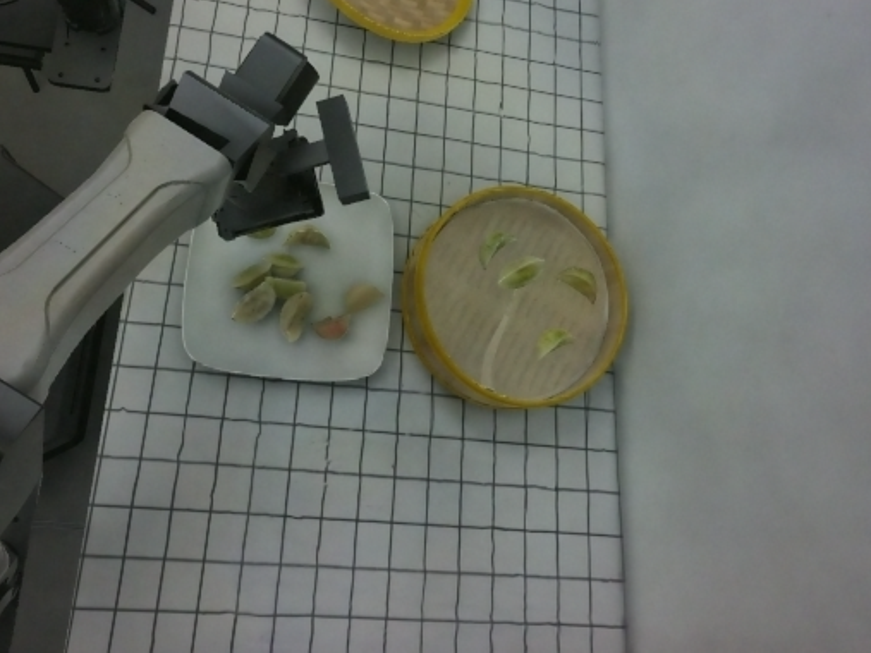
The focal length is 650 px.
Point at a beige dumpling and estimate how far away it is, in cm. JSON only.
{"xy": [296, 311], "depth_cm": 73.1}
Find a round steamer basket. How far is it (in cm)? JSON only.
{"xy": [416, 327], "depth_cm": 74.6}
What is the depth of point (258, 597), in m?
0.675
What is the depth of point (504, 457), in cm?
76.5
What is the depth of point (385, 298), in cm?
77.2
